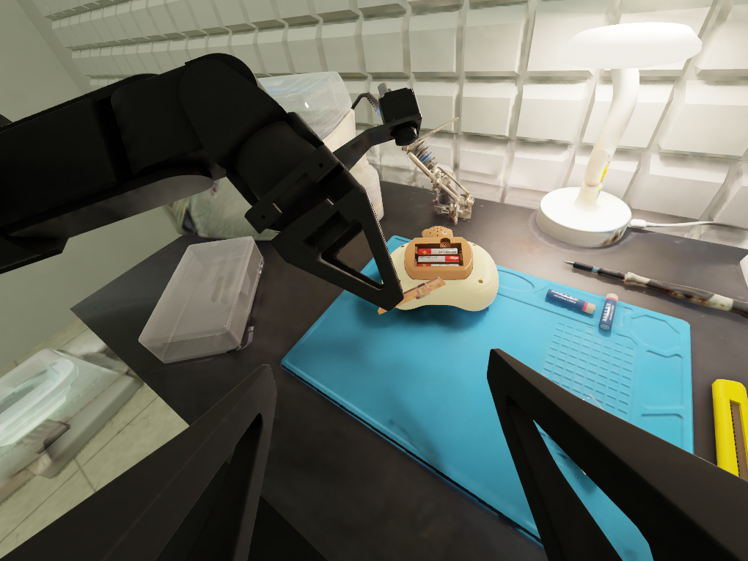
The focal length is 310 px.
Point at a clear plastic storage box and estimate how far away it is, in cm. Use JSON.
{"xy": [207, 304], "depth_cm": 33.8}
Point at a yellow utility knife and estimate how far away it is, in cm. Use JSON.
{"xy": [730, 421], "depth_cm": 22.3}
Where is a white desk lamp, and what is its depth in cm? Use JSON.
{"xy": [565, 222], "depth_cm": 37.9}
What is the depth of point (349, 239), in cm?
24.9
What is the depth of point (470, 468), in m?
0.231
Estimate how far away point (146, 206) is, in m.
0.253
